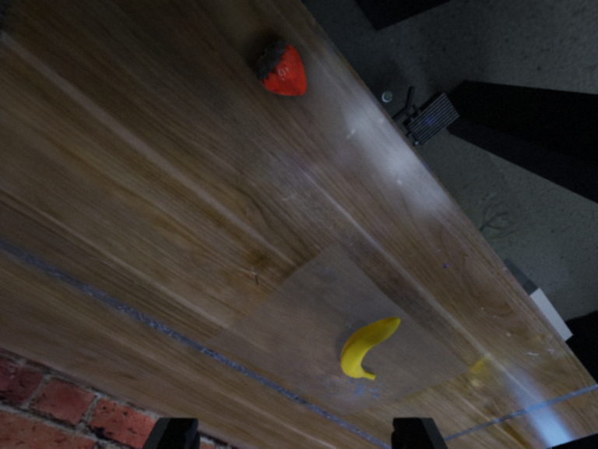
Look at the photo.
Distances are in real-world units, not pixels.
> how far away is the spot at pixel (532, 213) from the spot at pixel (583, 67)
Roughly 61.7 centimetres.
> How far does the yellow banana at (358, 347) lie from the point of view of this shot?
It's 44.6 centimetres away.
> Say the depth of the translucent sheet at (293, 317).
About 45.5 centimetres.
> How far is the spot at pixel (583, 67) from where the picture was taken?
Looks like 102.4 centimetres.
> dist the translucent sheet at (293, 317) to the yellow banana at (358, 347)?
Approximately 11.4 centimetres.
> Which is closer: the spot at pixel (532, 213), the spot at pixel (381, 178)?
The spot at pixel (381, 178) is nearer the lens.
> How far does the spot at pixel (564, 139) lie from the point of view of this shot?
The spot at pixel (564, 139) sits about 56.8 centimetres away.
> distance from camera to the spot at pixel (36, 196)?
It's roughly 34.7 centimetres from the lens.
